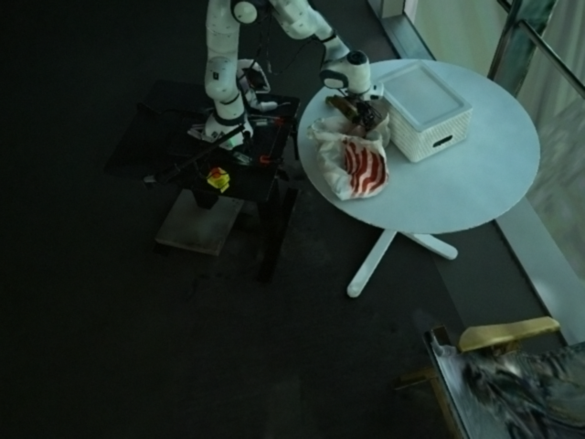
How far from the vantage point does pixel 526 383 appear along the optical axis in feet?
5.63

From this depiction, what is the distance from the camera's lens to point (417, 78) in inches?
75.22

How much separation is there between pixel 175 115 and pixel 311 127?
71.6cm

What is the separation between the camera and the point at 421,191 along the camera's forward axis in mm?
1777

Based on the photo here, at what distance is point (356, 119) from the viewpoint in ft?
5.38

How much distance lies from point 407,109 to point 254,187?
27.05 inches

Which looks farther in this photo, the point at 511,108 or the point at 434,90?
the point at 511,108

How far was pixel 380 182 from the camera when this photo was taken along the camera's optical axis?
5.713 ft

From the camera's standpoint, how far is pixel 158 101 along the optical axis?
2.18 metres

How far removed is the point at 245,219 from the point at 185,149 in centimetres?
76.7

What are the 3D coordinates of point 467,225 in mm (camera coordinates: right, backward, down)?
(646, -1677, 22)

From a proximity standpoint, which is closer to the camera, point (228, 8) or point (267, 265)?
point (228, 8)

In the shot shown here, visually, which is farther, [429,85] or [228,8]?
[429,85]

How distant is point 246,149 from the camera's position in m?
1.94

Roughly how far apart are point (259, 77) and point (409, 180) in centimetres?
80.5

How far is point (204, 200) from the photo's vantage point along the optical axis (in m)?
2.52

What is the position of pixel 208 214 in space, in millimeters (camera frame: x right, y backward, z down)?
(-474, -2573, -28)
